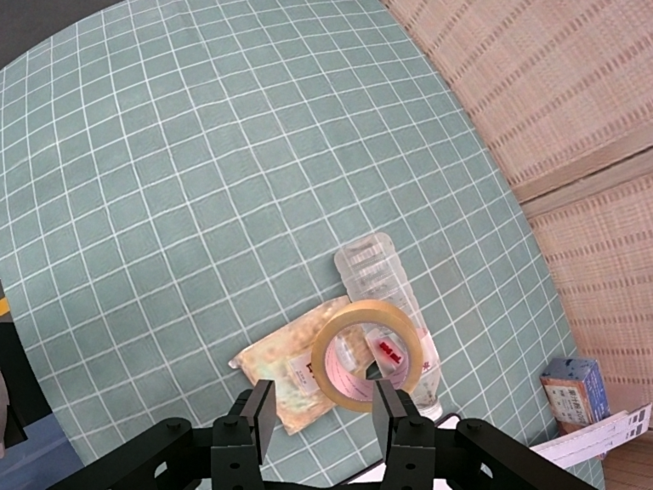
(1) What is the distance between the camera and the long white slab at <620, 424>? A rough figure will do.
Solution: approximately 0.31 m
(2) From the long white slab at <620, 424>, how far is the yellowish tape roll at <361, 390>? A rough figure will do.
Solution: approximately 0.43 m
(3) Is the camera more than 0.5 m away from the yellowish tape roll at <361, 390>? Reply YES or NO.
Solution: NO
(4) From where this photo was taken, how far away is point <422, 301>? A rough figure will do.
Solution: approximately 0.40 m
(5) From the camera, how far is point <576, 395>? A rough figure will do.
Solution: approximately 0.36 m
